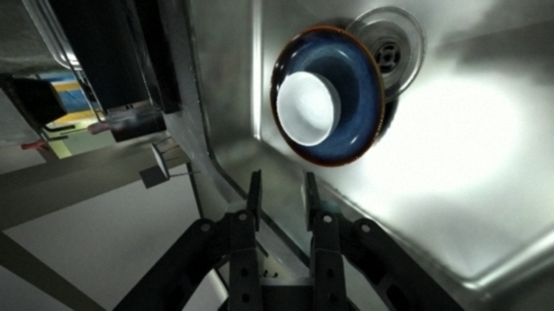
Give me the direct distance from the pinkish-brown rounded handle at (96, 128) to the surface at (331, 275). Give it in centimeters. I'd say 51.6 centimeters.
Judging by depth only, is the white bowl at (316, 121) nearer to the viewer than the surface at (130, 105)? yes
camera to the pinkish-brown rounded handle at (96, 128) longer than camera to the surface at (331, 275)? yes
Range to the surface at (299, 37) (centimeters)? Depth: 30.6 centimeters.
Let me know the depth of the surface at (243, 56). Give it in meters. It's roughly 0.415 meters from the lens.
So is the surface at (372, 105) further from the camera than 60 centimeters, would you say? no
